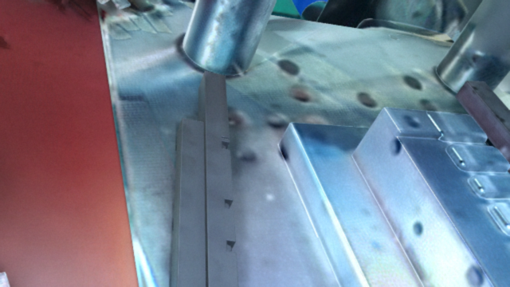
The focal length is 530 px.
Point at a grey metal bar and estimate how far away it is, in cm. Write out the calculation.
Position in the image: (204, 159)
Edge pixels: (175, 178), (231, 178)
Span in the image = 231 - 175 = 56 px
Actual span ~ 2.4 cm
Distance = focal length * actual span / span in the image = 530 * 2.4 / 56 = 22.7 cm
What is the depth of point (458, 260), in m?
0.203
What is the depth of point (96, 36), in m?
0.287
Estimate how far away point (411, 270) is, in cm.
22.3
